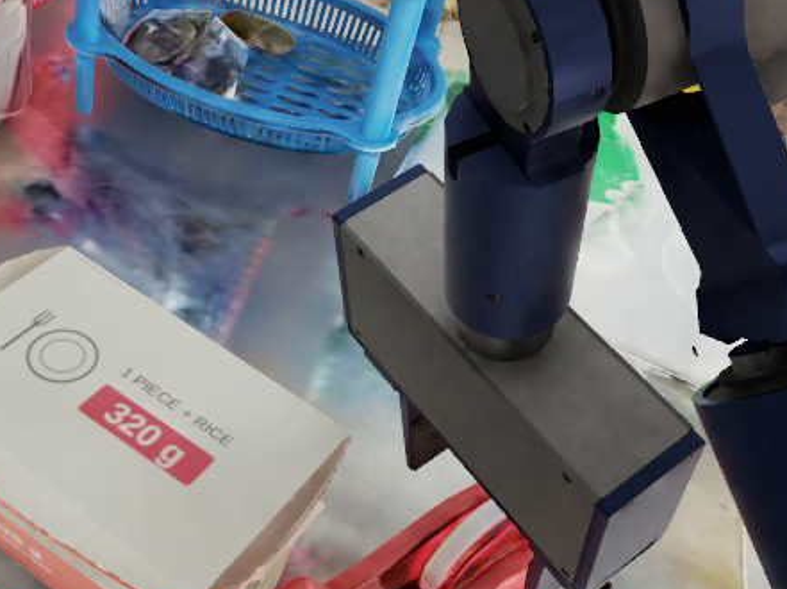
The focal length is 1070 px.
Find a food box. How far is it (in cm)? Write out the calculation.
Pixel: (157, 463)
Edges: (8, 555), (189, 326)
Size in the image = sqrt((189 - 8)^2 + (555 - 326)^2) = 292 px
Real size: about 12.7 cm
Depth = focal length * real size / size in the image = 1070 * 12.7 / 292 = 46.5 cm
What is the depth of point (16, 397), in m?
0.461
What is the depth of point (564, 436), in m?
0.353
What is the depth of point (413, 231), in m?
0.405
